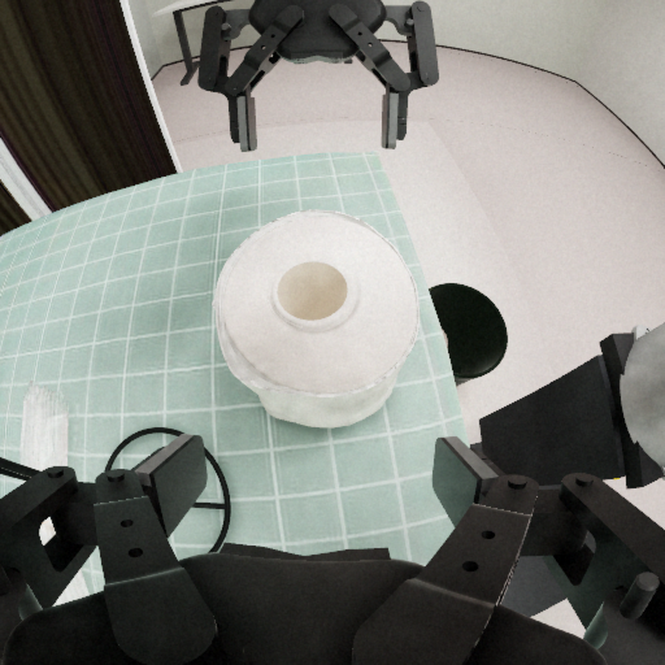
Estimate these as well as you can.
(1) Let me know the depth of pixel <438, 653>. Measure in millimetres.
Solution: about 20 millimetres
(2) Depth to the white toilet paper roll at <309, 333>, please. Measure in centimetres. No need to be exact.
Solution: about 18 centimetres
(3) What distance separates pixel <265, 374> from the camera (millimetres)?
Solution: about 167 millimetres
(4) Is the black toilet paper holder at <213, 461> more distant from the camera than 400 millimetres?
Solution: no
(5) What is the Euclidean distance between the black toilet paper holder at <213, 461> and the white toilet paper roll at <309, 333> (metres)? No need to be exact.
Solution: about 0.15 metres
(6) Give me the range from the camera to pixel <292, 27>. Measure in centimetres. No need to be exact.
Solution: about 13 centimetres
